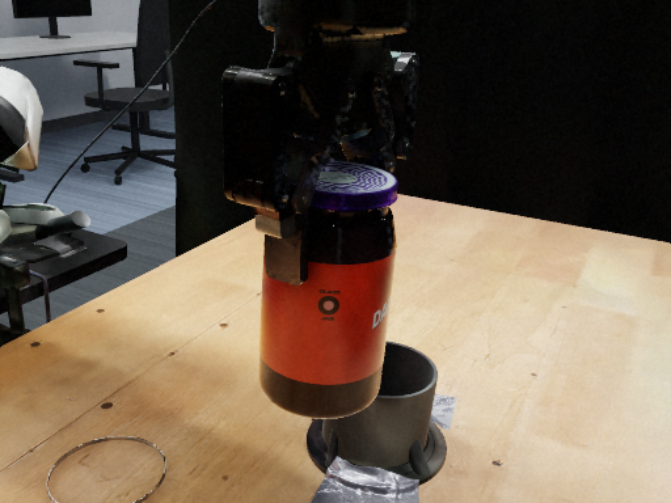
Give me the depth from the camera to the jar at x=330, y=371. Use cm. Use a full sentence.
Relative to the camera, the jar at x=330, y=371 sits at a depth of 35.9 centimetres.

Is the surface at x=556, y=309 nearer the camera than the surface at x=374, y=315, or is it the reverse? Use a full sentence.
Between the surface at x=374, y=315 and the surface at x=556, y=309, the nearer to the camera turns out to be the surface at x=374, y=315.

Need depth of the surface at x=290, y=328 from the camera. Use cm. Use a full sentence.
The camera is separated from the surface at x=290, y=328 by 35.5 centimetres.

